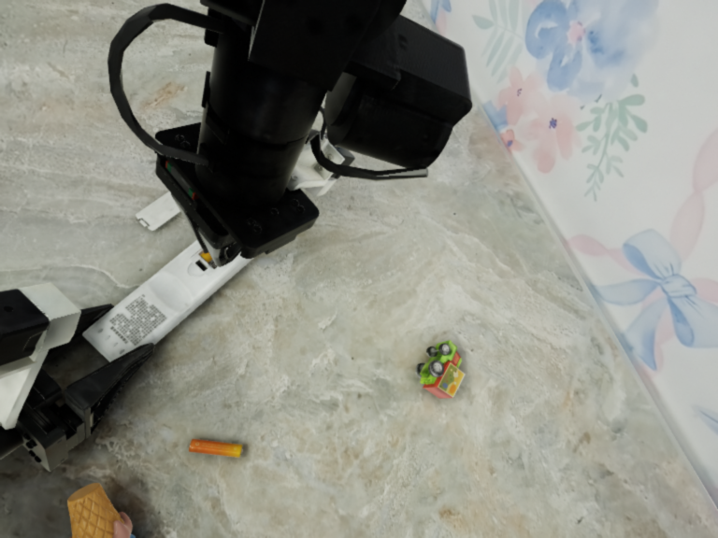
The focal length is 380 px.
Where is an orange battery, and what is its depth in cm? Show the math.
Pixel: (209, 447)
Endpoints: (189, 445), (242, 451)
Span in pixels = √((242 − 189)² + (451 − 445)²) = 53 px
Physical span ≈ 4.4 cm
Depth = focal length × physical span ÷ span in pixels = 380 × 4.4 ÷ 53 = 31.5 cm
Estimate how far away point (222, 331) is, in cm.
36.9
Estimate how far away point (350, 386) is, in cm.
38.1
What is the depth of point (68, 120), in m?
0.40
